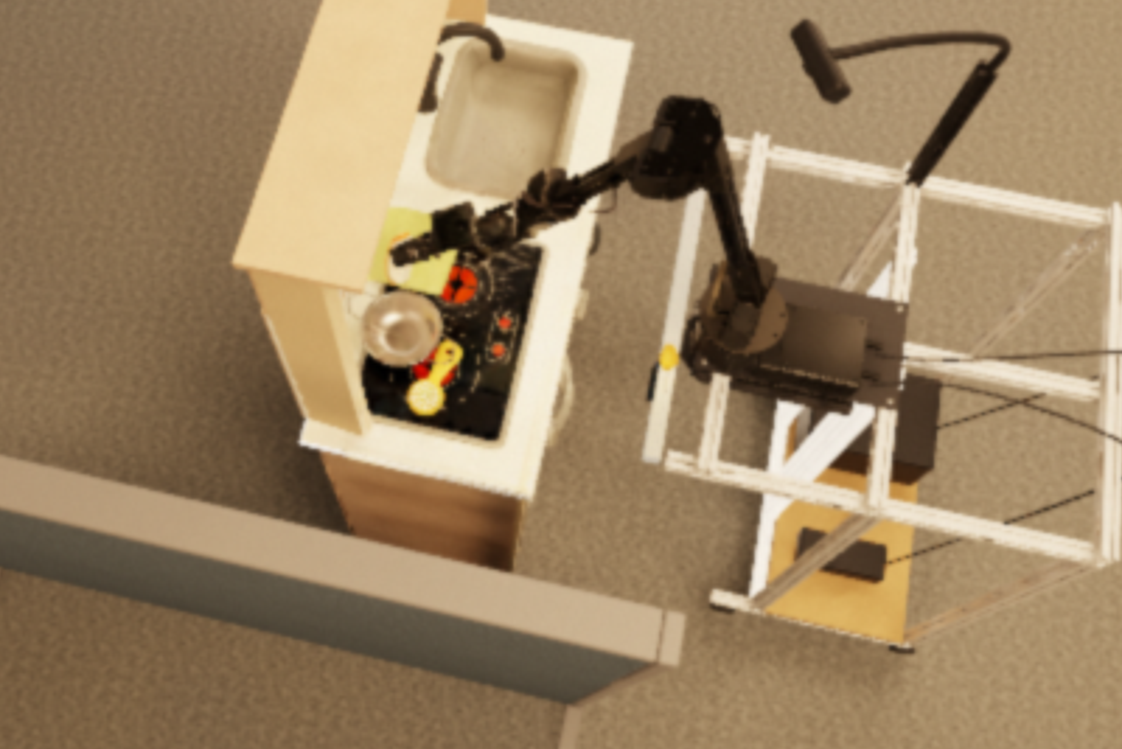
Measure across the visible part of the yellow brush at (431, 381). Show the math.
True size ≈ 9.7 cm
Edge pixels: (419, 414), (447, 342)
Apparent size = √((447 − 419)² + (414 − 342)²) = 77 px
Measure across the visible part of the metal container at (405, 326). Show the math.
True size ≈ 10.0 cm
Edge pixels: (359, 328), (442, 328)
Apparent size = 442 − 359 = 83 px
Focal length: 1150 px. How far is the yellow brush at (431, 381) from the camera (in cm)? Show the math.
Distance = focal length × true size / apparent size = 1150 × 9.7 / 77 = 144.9 cm
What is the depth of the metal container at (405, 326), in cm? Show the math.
Distance = focal length × true size / apparent size = 1150 × 10.0 / 83 = 138.6 cm
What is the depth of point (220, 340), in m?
2.148
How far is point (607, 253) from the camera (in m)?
2.212
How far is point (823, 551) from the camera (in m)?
1.496
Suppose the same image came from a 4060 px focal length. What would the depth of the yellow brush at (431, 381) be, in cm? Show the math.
Distance = focal length × true size / apparent size = 4060 × 9.7 / 77 = 511.5 cm
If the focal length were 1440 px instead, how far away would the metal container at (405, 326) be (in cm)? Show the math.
Distance = focal length × true size / apparent size = 1440 × 10.0 / 83 = 173.5 cm
